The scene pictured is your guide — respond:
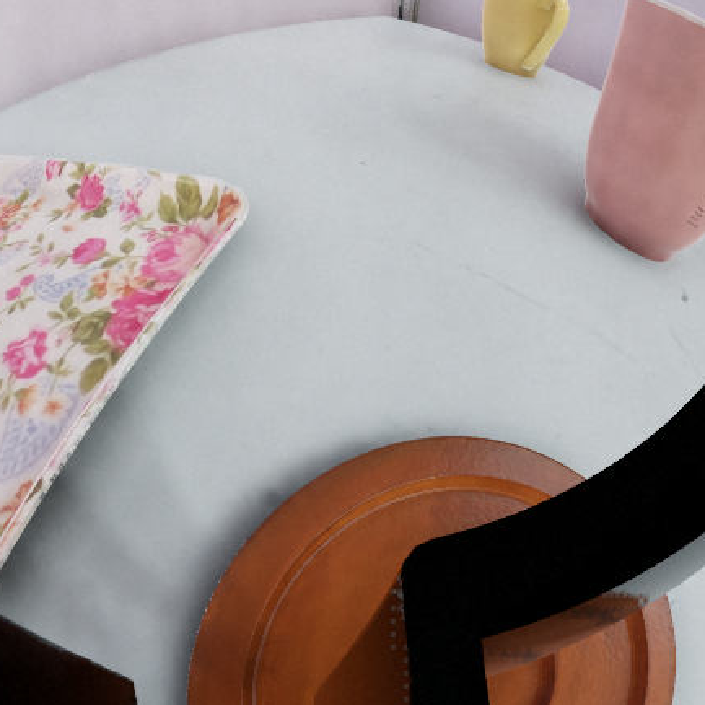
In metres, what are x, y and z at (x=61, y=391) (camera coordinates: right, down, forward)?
(-0.081, 0.011, 0.109)

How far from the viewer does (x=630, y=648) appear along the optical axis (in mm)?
80

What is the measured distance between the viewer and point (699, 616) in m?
0.090

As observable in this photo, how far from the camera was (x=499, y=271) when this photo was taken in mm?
168

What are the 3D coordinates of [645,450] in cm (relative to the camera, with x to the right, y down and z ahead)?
(1.1, 0.3, 1.5)

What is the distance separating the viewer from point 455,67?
0.362 metres

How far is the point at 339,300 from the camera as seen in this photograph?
0.147m

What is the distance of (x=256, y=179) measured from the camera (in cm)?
19.1

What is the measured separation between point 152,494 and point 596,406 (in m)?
0.132

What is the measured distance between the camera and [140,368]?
122 mm

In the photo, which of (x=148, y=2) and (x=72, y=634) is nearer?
(x=72, y=634)

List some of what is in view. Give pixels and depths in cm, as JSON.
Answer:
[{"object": "yellow cup", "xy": [538, 18], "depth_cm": 32.4}, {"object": "pink cup", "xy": [692, 80], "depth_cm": 12.0}]

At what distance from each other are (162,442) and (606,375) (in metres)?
0.141

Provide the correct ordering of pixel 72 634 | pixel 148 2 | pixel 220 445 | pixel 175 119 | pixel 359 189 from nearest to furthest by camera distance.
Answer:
pixel 72 634 → pixel 220 445 → pixel 359 189 → pixel 175 119 → pixel 148 2

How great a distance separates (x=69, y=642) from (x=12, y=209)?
18.7 cm

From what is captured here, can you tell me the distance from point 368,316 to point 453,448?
0.054m

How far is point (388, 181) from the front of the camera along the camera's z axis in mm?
201

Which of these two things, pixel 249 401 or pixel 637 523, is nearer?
pixel 637 523
